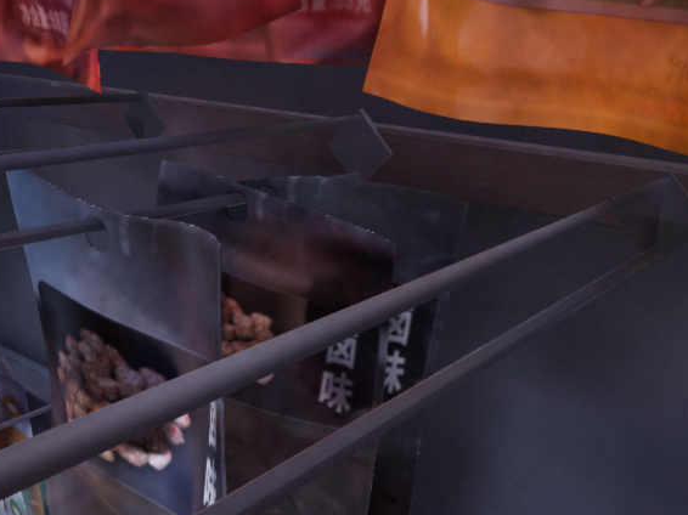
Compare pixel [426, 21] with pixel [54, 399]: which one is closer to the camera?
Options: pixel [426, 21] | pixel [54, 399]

pixel [426, 21]

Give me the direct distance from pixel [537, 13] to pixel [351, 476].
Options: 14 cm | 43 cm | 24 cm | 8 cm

24 cm

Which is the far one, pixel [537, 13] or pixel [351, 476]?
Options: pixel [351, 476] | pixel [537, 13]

pixel [351, 476]

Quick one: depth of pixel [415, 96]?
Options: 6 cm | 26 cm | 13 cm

26 cm

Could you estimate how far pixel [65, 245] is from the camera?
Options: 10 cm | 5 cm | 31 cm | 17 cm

31 cm

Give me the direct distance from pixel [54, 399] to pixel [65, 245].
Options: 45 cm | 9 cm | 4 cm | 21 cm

9 cm

